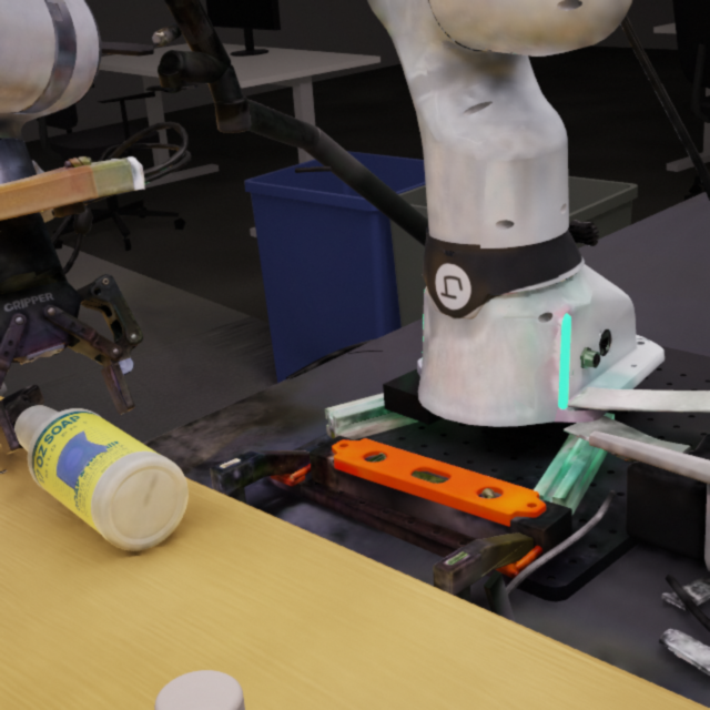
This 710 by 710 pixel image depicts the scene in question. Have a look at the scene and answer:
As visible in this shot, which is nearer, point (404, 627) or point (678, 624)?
point (404, 627)

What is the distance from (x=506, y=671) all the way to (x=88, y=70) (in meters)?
0.502

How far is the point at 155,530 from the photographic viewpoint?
2.615 ft

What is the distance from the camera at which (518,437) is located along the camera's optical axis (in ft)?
3.227

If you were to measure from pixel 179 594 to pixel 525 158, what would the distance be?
1.288ft

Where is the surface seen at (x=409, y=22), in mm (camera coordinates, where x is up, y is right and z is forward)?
(247, 41, 851)

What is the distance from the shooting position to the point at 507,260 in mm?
860

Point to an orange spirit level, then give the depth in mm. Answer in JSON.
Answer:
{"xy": [372, 475], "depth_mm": 881}

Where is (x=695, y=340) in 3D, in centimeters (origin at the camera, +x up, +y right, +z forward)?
(1.6, 35.3, 119.1)

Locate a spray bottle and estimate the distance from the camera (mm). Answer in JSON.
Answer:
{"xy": [89, 468], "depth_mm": 787}

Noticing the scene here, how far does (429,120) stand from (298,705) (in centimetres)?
44.0

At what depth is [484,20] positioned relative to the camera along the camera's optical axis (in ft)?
2.543

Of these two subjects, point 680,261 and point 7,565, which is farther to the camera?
point 680,261

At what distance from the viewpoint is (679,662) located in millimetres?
703

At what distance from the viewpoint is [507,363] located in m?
0.885

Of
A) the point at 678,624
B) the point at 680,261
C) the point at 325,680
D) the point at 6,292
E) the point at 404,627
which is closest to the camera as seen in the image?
the point at 325,680

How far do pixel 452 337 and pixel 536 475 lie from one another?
0.131 meters

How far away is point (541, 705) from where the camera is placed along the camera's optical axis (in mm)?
618

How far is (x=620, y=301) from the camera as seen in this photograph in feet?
3.127
